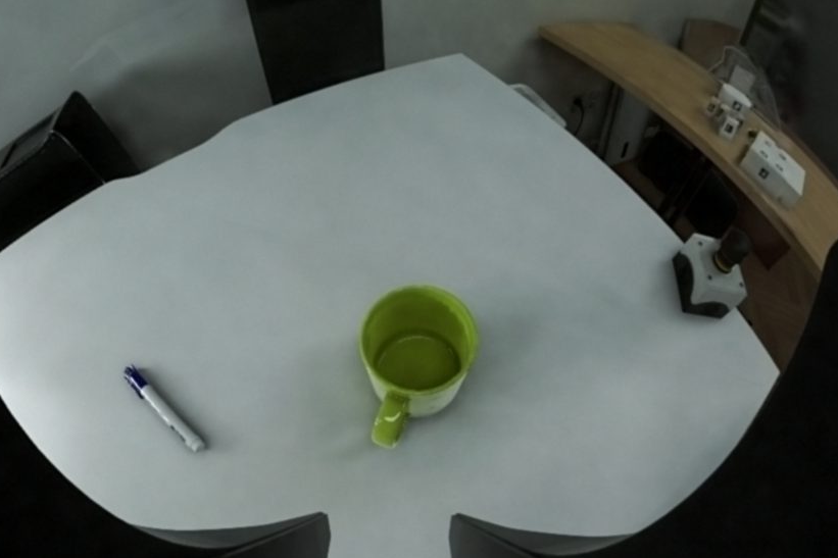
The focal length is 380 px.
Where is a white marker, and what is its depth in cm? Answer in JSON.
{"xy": [173, 421], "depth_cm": 30.3}
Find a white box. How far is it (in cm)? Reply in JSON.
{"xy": [783, 182], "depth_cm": 50.2}
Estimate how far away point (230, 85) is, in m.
0.81
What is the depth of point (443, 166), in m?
0.50
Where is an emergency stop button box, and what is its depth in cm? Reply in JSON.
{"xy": [696, 264], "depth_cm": 34.8}
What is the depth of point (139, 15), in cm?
56.4
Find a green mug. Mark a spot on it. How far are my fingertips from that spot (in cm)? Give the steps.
Where the fingertips would meet: at (389, 526), depth ≈ 9.3 cm
Green mug: at (415, 369), depth ≈ 34.2 cm
Forward = object depth − fingertip depth = 34.2 − 9.3 = 24.9 cm
Right of the fingertips ≈ 2.0 cm
Down from the fingertips ≈ 2.3 cm
Total distance = √(forward² + right² + down²) = √(24.9² + 2.0² + 2.3²) = 25.1 cm
